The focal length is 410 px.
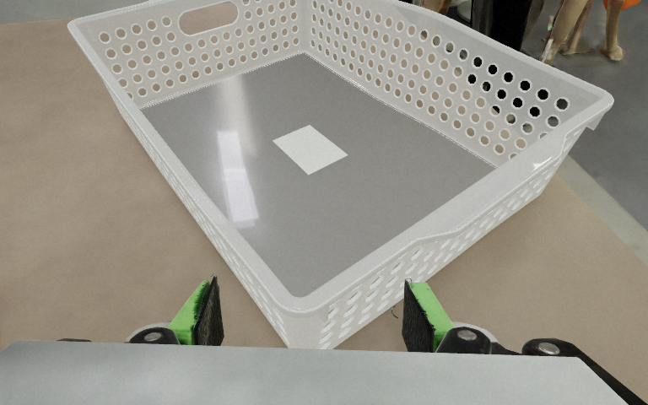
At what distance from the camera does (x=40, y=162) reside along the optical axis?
0.299 metres

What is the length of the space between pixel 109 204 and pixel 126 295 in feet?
0.252

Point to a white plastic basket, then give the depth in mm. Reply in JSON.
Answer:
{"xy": [311, 191], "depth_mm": 272}

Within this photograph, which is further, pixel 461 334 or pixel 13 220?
pixel 13 220

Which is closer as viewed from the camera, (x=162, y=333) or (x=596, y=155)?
(x=162, y=333)

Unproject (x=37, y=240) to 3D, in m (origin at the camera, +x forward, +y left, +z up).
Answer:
(0.247, 0.174, -0.023)

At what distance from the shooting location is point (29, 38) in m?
0.446

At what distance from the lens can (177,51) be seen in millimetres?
422

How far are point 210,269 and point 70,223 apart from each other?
102 millimetres

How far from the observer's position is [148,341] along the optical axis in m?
0.103

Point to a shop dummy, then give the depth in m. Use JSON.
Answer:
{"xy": [566, 15], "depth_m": 1.666}

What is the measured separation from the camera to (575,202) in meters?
0.267

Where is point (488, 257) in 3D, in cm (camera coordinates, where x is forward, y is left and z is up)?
(23.6, -9.6, -3.2)

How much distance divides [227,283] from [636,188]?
184.1cm

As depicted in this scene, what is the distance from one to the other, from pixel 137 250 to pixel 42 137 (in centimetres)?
15.7

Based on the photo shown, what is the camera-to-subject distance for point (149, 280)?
0.227 meters

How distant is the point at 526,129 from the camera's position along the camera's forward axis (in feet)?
6.021

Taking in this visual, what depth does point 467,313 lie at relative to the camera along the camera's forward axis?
0.212m

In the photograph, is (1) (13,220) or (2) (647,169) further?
(2) (647,169)
